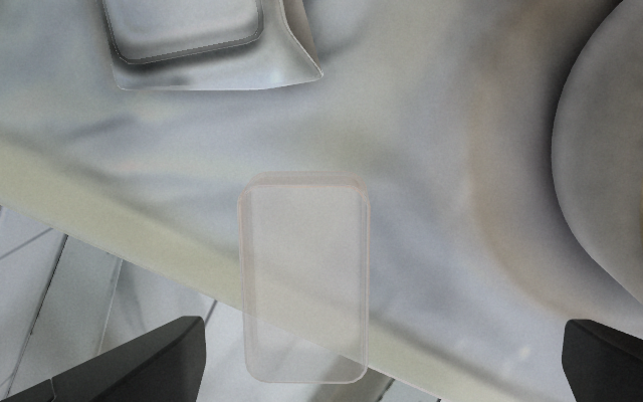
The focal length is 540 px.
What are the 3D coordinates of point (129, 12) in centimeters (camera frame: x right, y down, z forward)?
(-4.1, -4.0, 11.4)

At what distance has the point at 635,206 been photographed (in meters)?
0.096

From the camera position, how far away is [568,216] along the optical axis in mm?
138

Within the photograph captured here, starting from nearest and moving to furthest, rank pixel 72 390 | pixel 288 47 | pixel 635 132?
pixel 72 390 → pixel 635 132 → pixel 288 47

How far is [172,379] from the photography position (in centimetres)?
8.9

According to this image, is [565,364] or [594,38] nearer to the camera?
[565,364]

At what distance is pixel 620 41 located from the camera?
11.4 cm

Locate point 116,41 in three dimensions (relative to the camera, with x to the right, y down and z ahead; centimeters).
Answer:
(-4.4, -3.4, 11.5)

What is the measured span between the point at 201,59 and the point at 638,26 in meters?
0.092

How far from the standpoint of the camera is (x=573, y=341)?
0.101 meters

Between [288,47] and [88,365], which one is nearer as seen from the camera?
[88,365]

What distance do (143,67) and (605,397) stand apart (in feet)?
0.364

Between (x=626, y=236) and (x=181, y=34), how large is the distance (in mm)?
98

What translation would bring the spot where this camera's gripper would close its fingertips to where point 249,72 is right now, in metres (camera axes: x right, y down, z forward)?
(-0.028, -0.057, 0.011)

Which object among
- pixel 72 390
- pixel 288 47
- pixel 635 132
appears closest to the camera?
pixel 72 390

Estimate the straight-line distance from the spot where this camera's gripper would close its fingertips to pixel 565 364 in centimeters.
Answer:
3.6

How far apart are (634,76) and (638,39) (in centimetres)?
1.1

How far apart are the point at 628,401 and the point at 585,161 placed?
0.053 m

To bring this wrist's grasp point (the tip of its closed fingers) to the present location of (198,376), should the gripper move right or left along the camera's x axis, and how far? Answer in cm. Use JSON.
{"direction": "left", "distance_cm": 3.6}

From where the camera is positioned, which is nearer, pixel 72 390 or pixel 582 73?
pixel 72 390

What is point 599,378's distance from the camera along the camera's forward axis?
0.299 feet

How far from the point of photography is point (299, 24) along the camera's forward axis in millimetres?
125

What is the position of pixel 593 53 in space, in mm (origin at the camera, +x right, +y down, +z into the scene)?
(63, -34, 124)

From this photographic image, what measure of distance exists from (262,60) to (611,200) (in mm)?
77

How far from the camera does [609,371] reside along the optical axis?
0.088m

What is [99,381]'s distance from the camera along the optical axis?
7.4 centimetres

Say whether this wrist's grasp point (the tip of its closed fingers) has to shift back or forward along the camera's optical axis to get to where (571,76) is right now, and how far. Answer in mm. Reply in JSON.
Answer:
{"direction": "forward", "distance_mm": 24}
